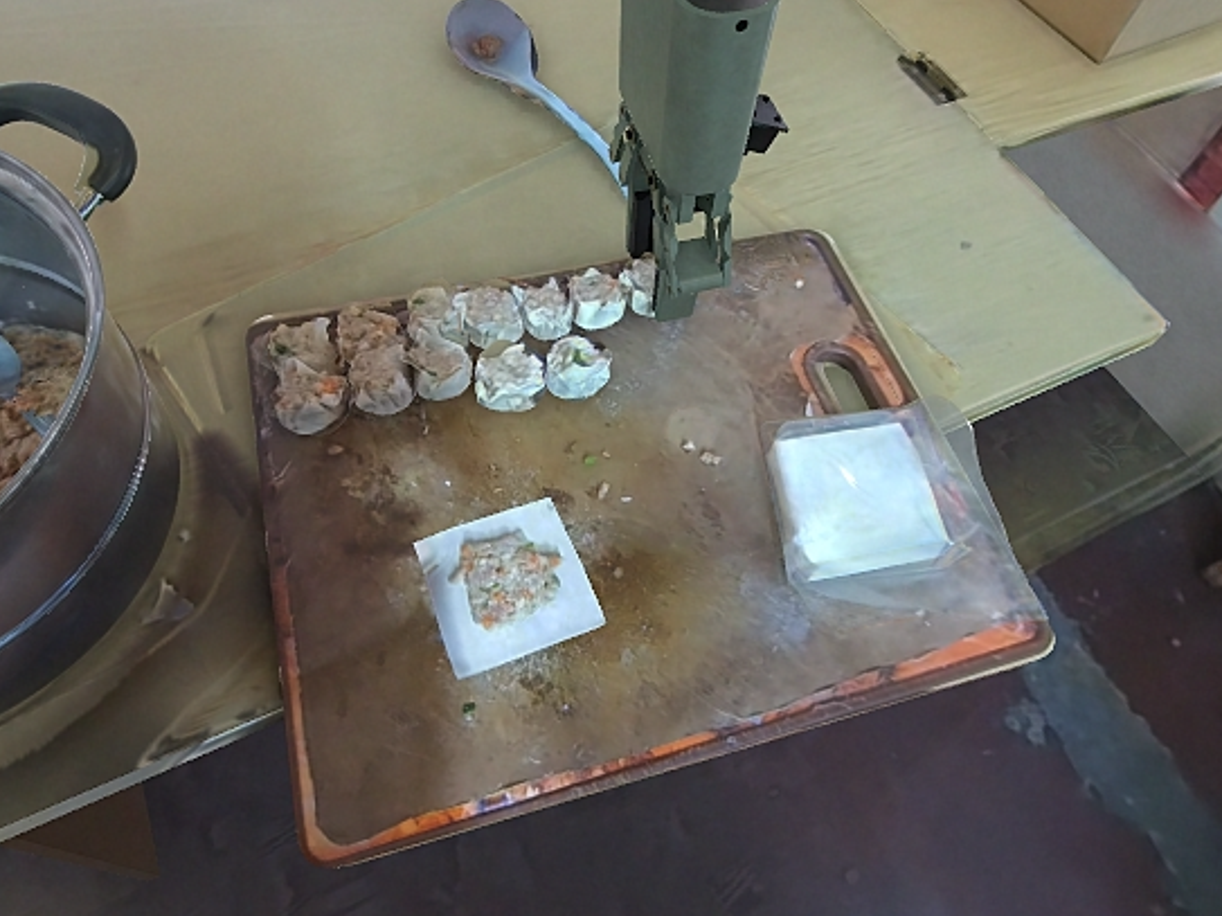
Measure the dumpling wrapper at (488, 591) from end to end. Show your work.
True size ≈ 7.5 cm
Opposite edges: (435, 612), (578, 557)
Size in pixels = √((578 - 435)² + (612 - 557)²) = 153 px
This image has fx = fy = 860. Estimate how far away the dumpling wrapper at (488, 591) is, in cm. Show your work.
Depth = focal length × true size / size in pixels = 860 × 7.5 / 153 = 42.2 cm
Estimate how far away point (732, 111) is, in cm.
36.6
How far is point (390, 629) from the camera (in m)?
0.412
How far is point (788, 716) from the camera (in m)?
0.407
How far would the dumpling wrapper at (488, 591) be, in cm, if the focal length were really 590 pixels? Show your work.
Depth = focal length × true size / size in pixels = 590 × 7.5 / 153 = 28.9 cm
